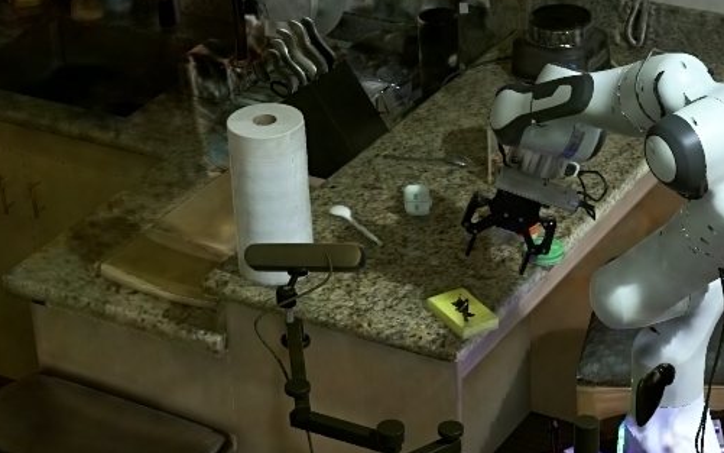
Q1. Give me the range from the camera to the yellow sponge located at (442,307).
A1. About 3.40 metres

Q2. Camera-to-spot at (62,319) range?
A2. About 3.83 metres

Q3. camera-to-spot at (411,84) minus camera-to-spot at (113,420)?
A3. About 0.57 metres

